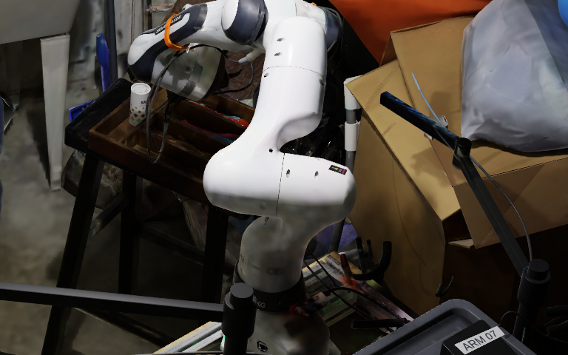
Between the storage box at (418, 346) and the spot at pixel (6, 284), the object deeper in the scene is the storage box at (418, 346).
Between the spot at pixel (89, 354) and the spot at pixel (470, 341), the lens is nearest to the spot at pixel (470, 341).
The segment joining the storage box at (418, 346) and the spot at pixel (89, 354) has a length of 1.5 m.
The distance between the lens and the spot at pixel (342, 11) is 4.3 m.
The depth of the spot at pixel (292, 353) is 3.5 m.
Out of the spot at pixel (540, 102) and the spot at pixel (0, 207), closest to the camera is the spot at pixel (540, 102).
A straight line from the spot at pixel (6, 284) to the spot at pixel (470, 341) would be 0.9 m long.
